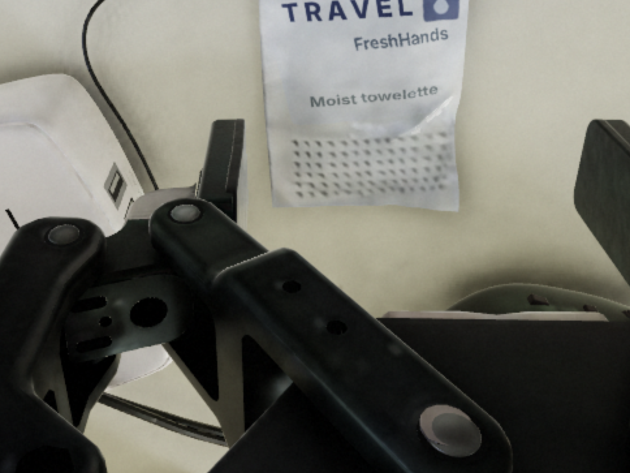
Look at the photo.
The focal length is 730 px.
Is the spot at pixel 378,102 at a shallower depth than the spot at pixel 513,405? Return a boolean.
false
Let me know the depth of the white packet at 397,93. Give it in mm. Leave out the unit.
219
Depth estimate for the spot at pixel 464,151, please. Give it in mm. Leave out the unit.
237
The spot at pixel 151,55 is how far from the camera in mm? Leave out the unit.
214
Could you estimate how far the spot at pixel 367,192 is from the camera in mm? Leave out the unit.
241
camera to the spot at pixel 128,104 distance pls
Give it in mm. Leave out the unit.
222
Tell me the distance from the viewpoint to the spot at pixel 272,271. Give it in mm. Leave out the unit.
96
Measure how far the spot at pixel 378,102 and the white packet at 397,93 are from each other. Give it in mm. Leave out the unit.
6
